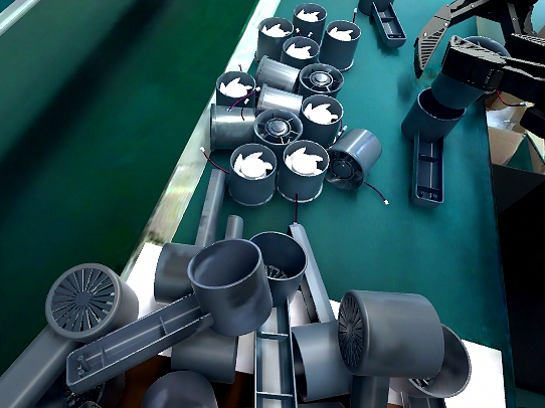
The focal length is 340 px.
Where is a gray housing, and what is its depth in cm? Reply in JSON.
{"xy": [427, 175], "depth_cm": 44.2}
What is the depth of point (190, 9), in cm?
66.2
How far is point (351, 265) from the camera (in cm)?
38.8
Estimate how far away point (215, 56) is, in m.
0.589
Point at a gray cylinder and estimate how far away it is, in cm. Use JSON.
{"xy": [240, 130], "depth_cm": 43.1}
